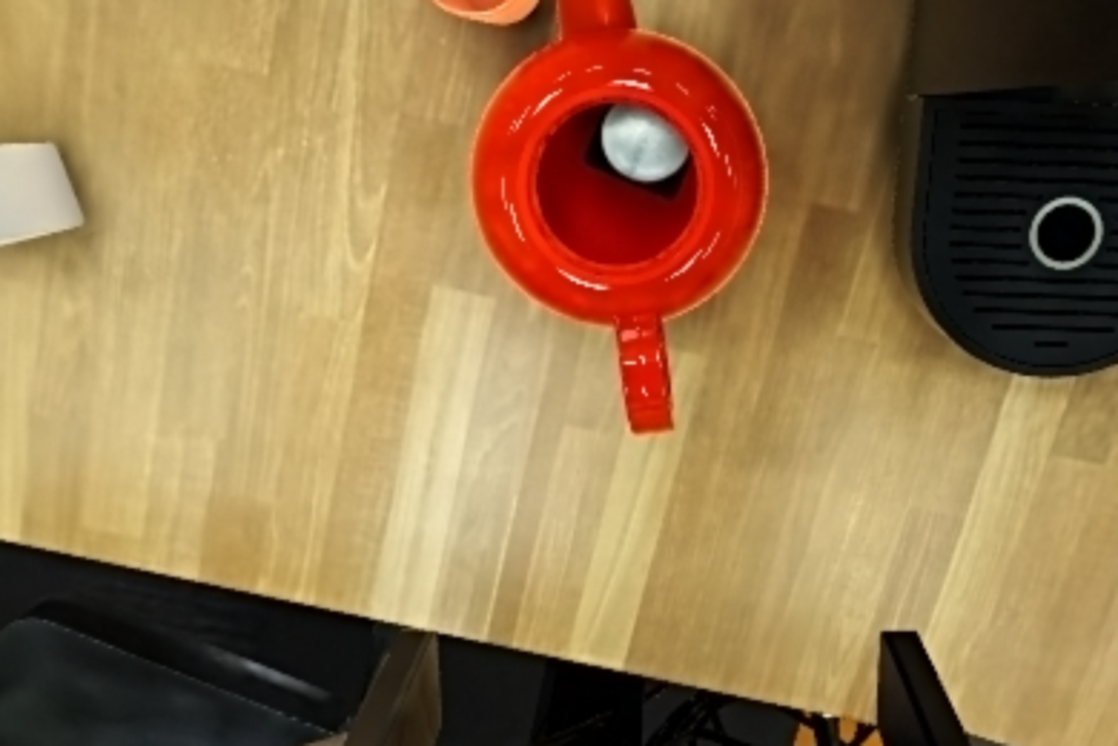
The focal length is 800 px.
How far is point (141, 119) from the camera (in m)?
0.329
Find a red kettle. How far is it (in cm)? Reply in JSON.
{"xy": [574, 239], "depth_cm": 33.4}
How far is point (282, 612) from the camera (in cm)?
118.9
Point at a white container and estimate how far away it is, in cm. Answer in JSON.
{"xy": [27, 173], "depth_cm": 31.0}
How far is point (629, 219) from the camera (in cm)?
33.3
